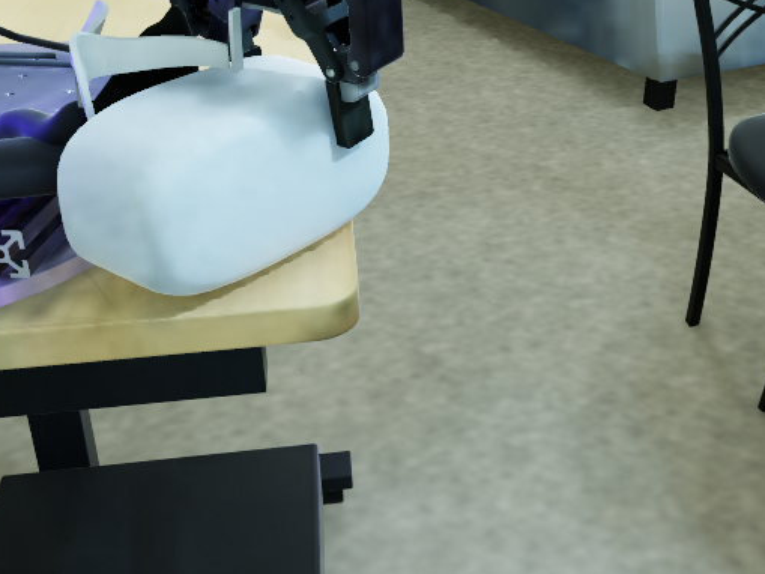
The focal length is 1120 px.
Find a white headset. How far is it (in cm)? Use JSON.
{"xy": [217, 146], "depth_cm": 50.0}
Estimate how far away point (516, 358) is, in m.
2.426
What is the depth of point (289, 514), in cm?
164.2
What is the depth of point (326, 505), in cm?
198.9
